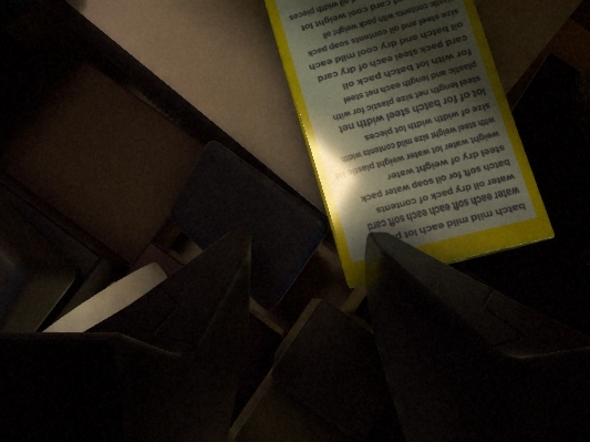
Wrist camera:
Question: Compute the x-y correction (gripper frame, no approach) needed to point the gripper at pixel (586, 316). I need it in cm.
Answer: 8.2 to the right and 3.3 down

Question: In 3D, how far are the fingertips from pixel (322, 294) in cm?
Answer: 6.3

Question: Please estimate the fingertips' distance from pixel (430, 143). I need it in cm.
Answer: 3.6

Question: How far away along the pointing direction is pixel (586, 316) from the gripper fingertips in cm?
Answer: 2.3

